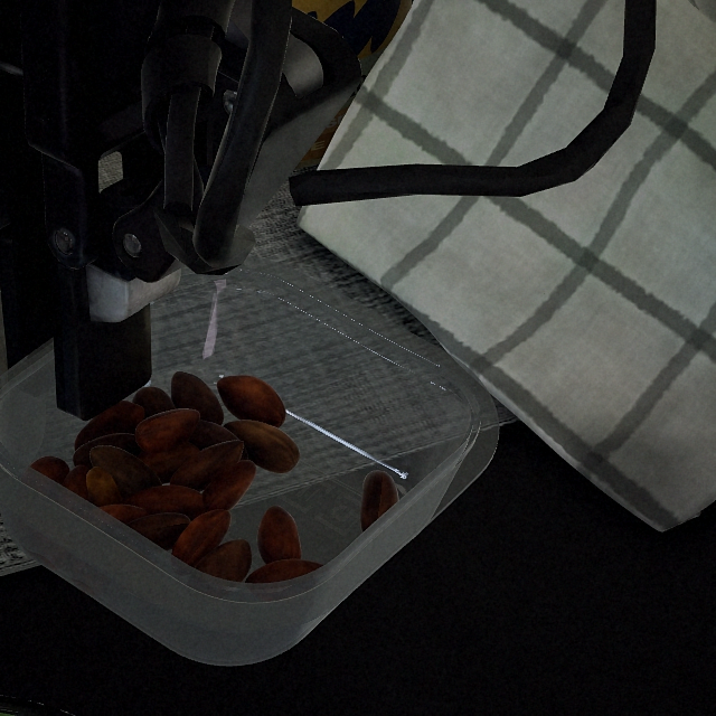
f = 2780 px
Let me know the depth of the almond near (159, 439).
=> 576mm
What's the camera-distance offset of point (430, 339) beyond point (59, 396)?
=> 125mm
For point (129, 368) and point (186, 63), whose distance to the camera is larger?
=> point (129, 368)
